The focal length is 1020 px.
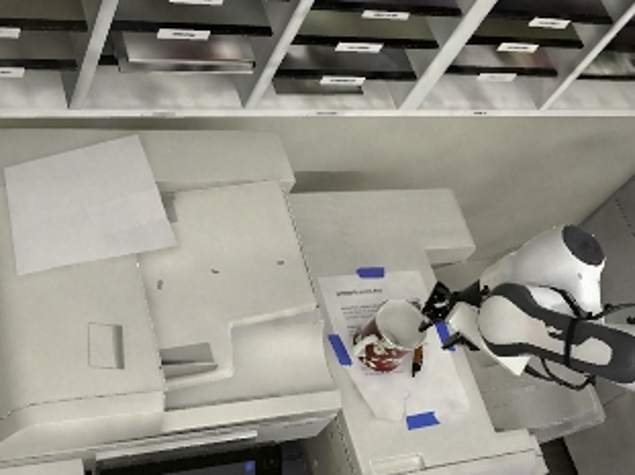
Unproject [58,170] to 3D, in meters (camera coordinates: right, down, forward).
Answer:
(-0.390, -0.101, 1.518)

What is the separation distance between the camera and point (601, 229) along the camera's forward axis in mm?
2820

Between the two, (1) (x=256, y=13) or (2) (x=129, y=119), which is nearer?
(1) (x=256, y=13)

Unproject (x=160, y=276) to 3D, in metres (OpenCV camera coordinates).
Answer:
(-0.238, 0.059, 1.539)

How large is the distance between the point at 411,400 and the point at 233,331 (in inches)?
13.19

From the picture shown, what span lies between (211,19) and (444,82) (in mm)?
453

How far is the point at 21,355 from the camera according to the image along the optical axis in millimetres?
1347

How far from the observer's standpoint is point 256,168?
1.687m

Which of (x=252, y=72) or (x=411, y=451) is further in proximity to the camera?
(x=411, y=451)

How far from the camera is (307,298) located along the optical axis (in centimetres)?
159.2

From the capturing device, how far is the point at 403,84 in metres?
1.491

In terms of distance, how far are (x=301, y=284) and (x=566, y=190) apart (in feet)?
4.265

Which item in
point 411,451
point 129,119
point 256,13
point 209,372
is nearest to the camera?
point 256,13

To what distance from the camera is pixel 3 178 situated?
4.839 feet

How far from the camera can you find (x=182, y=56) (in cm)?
126.4

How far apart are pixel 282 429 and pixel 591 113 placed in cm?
71.4

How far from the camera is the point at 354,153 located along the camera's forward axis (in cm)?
220.8
